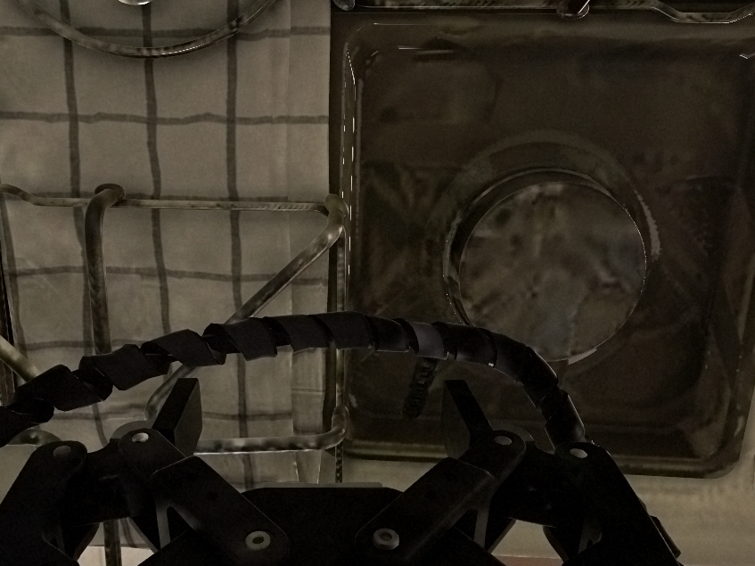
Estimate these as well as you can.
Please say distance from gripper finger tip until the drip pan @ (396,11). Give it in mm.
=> Close to 174 mm.
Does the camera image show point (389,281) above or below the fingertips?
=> In the camera image, point (389,281) is above the fingertips.
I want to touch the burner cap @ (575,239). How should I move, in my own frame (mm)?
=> 118 mm to the right, 41 mm up and 69 mm forward, relative to the hand.
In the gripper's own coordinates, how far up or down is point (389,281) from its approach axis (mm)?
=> Should be 11 mm up.
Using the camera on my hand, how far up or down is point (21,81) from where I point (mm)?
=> That's 110 mm up, gripper frame.
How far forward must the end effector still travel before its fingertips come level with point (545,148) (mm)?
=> Something like 103 mm.
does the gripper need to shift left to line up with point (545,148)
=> Nope
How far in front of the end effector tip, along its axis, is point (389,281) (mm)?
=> Something like 104 mm.
